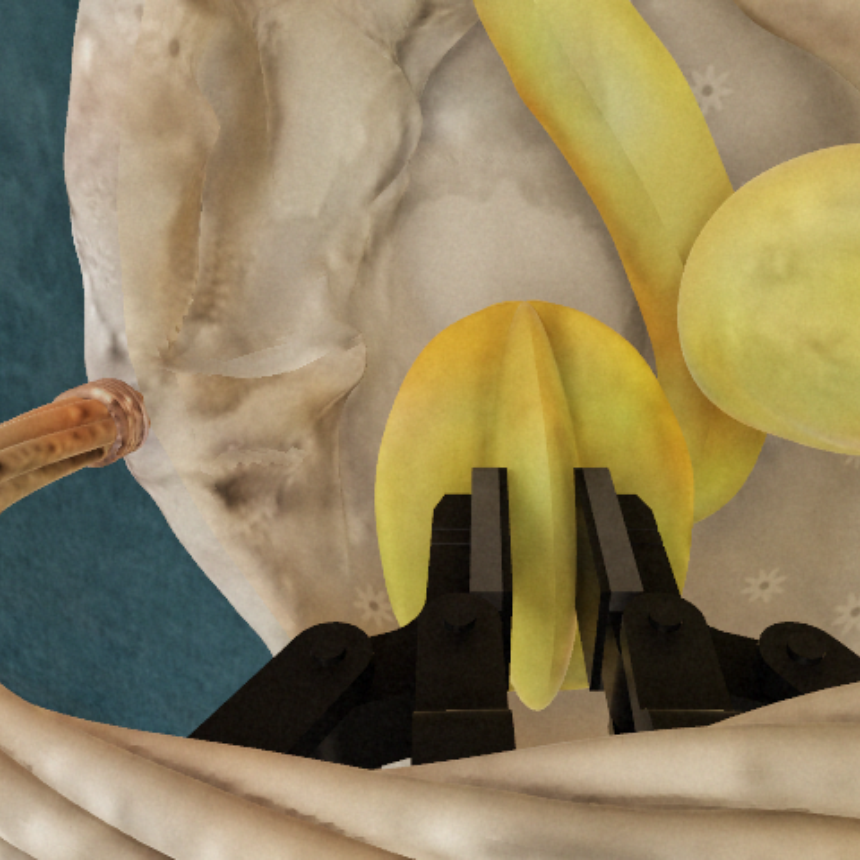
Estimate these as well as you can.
I want to touch the yellow fruit @ [805, 258]. How should I move, in my own frame? right by 4.6cm, then up by 4.8cm, then forward by 1.5cm
